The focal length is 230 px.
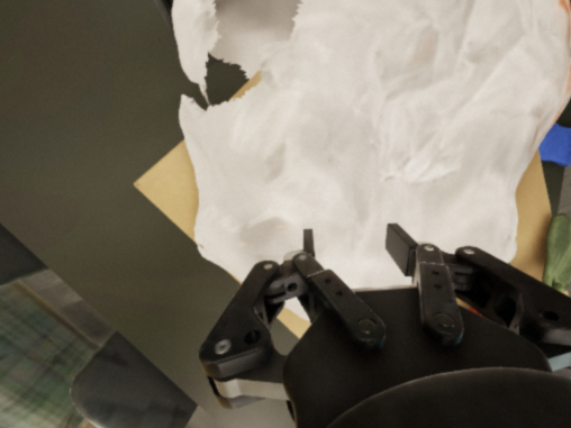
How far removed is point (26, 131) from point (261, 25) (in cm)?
54.2

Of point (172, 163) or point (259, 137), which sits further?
point (172, 163)

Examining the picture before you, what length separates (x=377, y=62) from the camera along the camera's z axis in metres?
0.148

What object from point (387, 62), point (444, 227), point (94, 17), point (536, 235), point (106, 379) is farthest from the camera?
point (106, 379)

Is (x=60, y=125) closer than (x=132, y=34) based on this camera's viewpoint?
No

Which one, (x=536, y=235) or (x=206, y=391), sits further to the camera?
(x=206, y=391)

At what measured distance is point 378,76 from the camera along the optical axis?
0.151m

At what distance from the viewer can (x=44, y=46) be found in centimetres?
45.4

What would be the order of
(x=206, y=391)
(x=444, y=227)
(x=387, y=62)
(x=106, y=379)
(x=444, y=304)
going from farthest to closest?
(x=206, y=391) → (x=106, y=379) → (x=444, y=227) → (x=387, y=62) → (x=444, y=304)

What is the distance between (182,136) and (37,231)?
41.0 cm

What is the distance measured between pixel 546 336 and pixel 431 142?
15.1cm

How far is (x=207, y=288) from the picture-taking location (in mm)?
617

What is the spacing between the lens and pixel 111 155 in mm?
509

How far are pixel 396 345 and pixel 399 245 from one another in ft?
0.271

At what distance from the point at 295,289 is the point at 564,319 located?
0.351ft

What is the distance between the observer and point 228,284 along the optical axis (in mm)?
610

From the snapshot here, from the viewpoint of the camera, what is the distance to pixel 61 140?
50.7cm

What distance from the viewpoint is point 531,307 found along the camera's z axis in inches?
2.71

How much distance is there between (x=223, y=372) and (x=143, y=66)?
0.527 metres

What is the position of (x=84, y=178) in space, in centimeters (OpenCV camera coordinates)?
(-39.7, -6.6, 53.0)

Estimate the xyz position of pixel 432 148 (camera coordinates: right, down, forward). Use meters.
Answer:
(0.121, -0.052, 0.175)

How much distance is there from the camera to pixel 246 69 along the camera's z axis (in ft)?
0.684

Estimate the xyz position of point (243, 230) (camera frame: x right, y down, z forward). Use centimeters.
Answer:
(-3.6, 1.8, 21.8)
